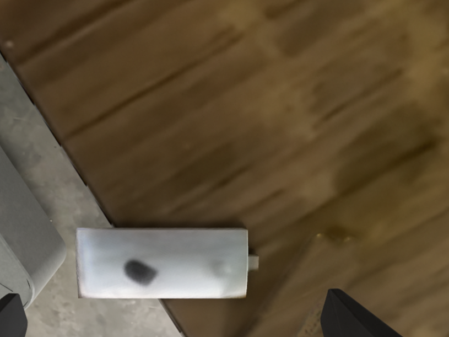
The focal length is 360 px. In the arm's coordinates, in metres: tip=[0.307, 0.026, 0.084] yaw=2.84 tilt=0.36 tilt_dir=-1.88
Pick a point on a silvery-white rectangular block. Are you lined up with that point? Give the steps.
Silvery-white rectangular block: pixel (172, 253)
Where the gripper would land: (172, 269)
Offset right in the image ≈ -0.001 m
Offset up in the image ≈ 0.005 m
Image right, in the arm's axes = (cos(yaw), sin(yaw)) = (cos(2.84), sin(2.84)) = (-0.955, 0.297)
Image up, in the arm's axes = (-sin(yaw), cos(yaw)) = (-0.297, -0.955)
Move = offset right · image right + offset up · image up = -0.001 · (-0.955, 0.297) + 0.005 · (-0.297, -0.955) = (-0.001, -0.005) m
New position = tip + move = (0.307, 0.026) + (-0.001, -0.005) = (0.306, 0.021) m
Distance to move = √((-0.001)² + (-0.005)²) = 0.005 m
Lined up (within 0.02 m)? 0.005 < 0.02, so yes
